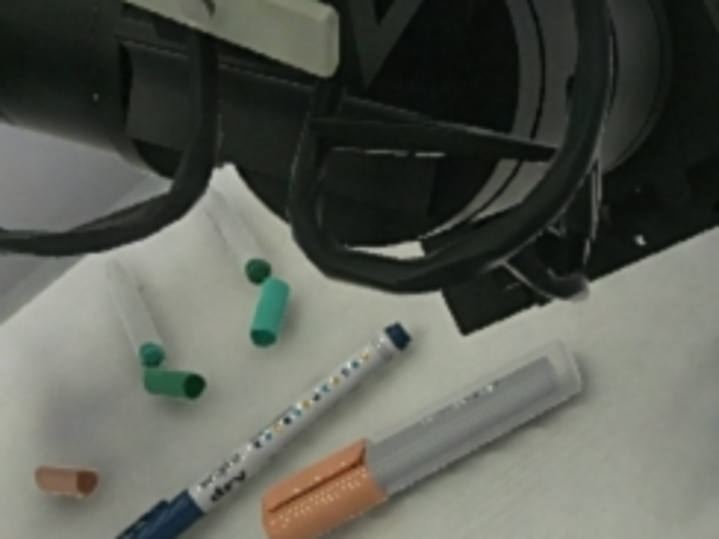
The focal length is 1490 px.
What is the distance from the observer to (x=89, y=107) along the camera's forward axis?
27.3 centimetres

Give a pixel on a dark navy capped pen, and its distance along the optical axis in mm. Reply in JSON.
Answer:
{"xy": [299, 419], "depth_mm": 556}

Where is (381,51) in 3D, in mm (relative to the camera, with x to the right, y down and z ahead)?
(3, -31, 217)

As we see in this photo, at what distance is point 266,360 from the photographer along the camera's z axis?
616mm

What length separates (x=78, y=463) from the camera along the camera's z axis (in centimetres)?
64.8

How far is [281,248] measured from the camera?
2.221 feet

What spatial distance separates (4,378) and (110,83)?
513 mm

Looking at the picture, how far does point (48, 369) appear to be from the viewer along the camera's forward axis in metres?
0.73

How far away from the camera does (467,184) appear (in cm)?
24.4

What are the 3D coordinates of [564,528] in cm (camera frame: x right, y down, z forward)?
(6.2, 7.9, 44.6)

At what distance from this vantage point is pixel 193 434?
0.61m

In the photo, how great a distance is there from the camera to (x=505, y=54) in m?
0.24
